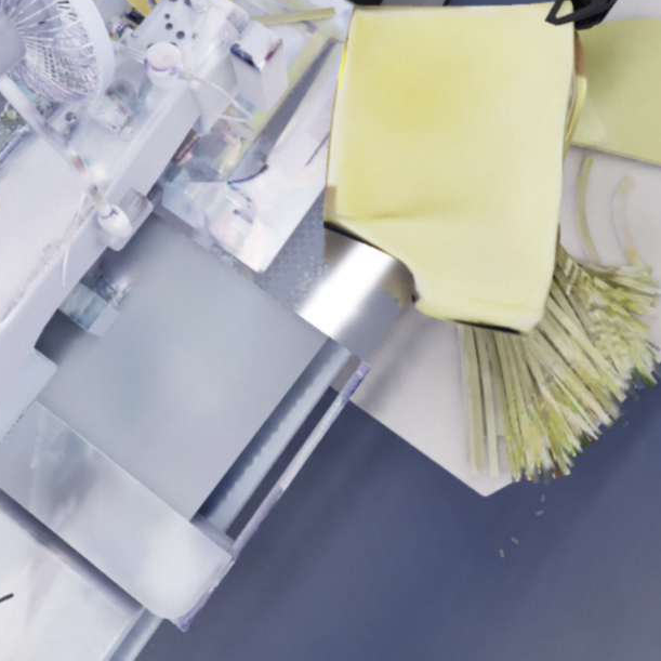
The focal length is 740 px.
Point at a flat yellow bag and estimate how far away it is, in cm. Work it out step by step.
Pixel: (481, 123)
Endpoints: (422, 313), (475, 6)
Size in pixels = √((475 − 422)² + (313 − 6)²) = 312 px
Real size ≈ 44.6 cm
Depth = focal length × real size / size in pixels = 740 × 44.6 / 312 = 105.8 cm
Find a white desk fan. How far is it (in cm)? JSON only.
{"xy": [7, 32], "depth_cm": 65.9}
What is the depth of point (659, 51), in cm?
146.3
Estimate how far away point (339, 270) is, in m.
1.092
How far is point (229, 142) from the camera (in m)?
1.138
